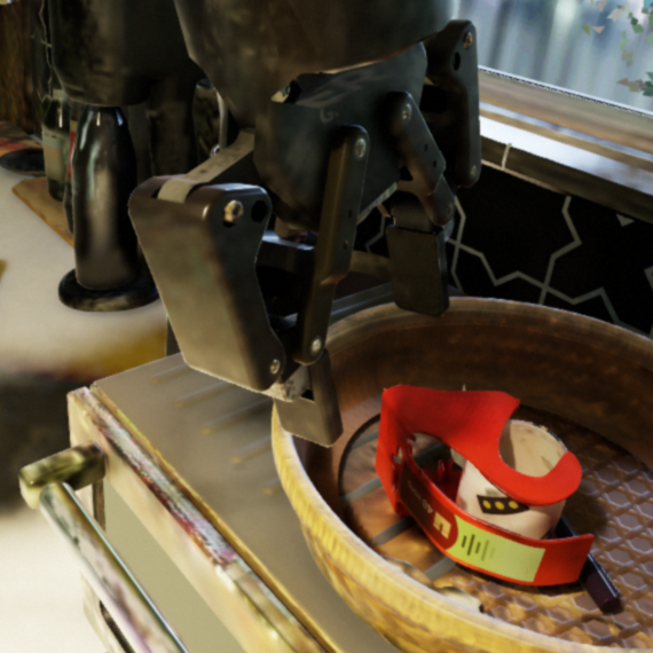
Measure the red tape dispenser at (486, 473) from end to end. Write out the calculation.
Real span: about 7.9 cm
Edges: (477, 570), (495, 390)
Span in pixels = sqrt((495 - 477)^2 + (570 - 390)^2) = 181 px
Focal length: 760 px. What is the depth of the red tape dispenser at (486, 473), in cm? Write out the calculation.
Distance from the camera = focal length * real span / span in pixels = 760 * 7.9 / 181 = 33.2 cm
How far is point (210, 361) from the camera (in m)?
0.203
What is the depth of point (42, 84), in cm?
156.5
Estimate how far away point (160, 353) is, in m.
0.944
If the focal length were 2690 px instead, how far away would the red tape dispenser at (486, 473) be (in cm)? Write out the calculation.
Distance from the camera = focal length * real span / span in pixels = 2690 * 7.9 / 181 = 117.4 cm
